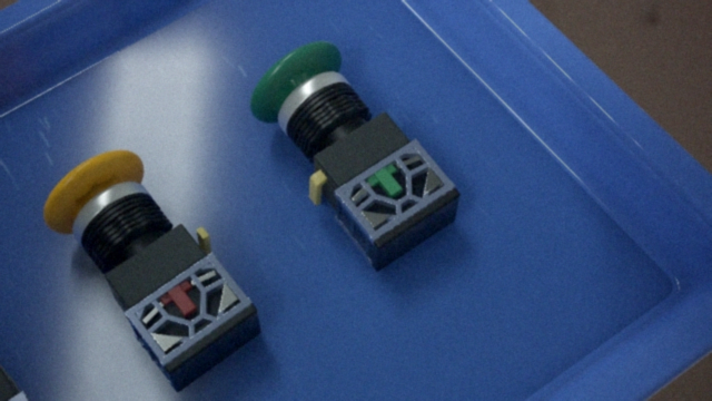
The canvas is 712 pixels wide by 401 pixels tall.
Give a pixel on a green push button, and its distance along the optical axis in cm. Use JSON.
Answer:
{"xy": [323, 120], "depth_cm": 41.0}

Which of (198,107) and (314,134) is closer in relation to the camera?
(314,134)

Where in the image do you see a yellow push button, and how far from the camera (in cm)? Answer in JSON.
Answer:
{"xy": [145, 273], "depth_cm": 38.6}

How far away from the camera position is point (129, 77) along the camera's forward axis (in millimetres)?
464

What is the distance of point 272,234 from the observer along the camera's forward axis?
1.388 ft

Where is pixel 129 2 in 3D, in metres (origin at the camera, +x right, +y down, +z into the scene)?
(-0.090, -0.079, 0.468)

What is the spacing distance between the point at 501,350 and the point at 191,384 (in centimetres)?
10.5

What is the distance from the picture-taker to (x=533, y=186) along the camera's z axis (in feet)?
1.40

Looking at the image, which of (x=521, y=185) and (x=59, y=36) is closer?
(x=521, y=185)

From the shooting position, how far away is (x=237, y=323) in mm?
380

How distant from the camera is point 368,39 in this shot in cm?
46.6

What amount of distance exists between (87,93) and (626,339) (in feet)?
0.74

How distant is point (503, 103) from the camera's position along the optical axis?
0.45m

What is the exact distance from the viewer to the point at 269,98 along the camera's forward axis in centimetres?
42.1

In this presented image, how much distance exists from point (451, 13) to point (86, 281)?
6.78 inches

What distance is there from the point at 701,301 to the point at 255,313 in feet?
0.47

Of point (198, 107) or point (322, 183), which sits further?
point (198, 107)

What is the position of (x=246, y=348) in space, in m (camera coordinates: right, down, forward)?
(-0.037, 0.050, 0.400)

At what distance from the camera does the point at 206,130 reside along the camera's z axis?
1.470ft
